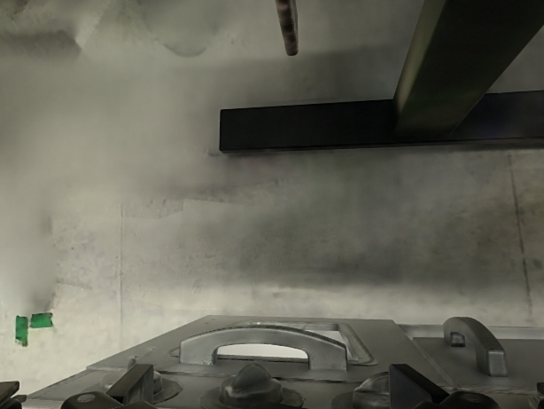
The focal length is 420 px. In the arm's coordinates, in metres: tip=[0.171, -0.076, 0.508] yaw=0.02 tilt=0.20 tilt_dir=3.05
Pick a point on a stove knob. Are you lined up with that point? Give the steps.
Stove knob: at (243, 393)
Where the gripper would land: (320, 291)
Error right in the image ≈ -0.023 m
Error up in the image ≈ -0.024 m
Image right, in the arm's axes = (cos(yaw), sin(yaw)) = (cos(0.02), sin(0.02)) = (1.000, 0.020)
Image up, in the arm's axes = (-sin(yaw), cos(yaw)) = (-0.020, 1.000)
Move = error right × image right + error up × image up = -0.023 × (1.000, 0.020) + (-0.024) × (-0.020, 1.000) = (-0.023, -0.024) m
New position = tip + move = (0.171, -0.076) + (-0.023, -0.024) = (0.148, -0.100) m
Length of the move = √((-0.023)² + (-0.024)²) = 0.033 m
Lined up (within 0.02 m)? 0.033 ≥ 0.02, so no
